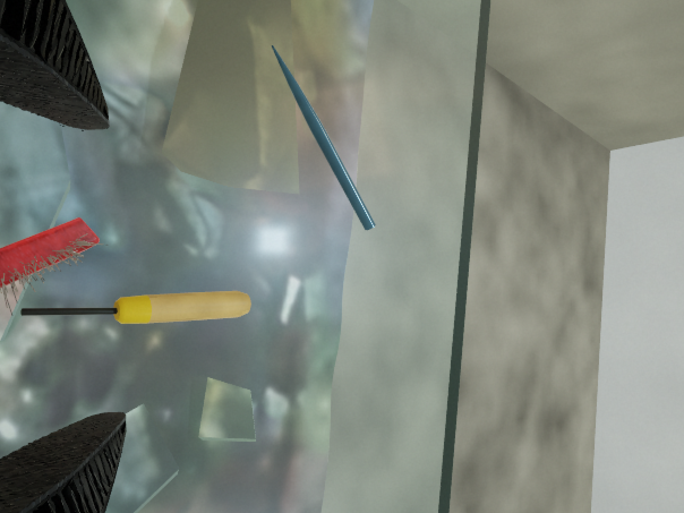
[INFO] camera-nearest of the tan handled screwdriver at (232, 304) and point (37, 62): point (37, 62)
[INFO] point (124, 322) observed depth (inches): 8.7
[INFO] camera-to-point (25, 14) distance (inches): 4.8
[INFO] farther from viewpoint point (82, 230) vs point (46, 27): point (82, 230)
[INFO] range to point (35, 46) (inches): 5.0
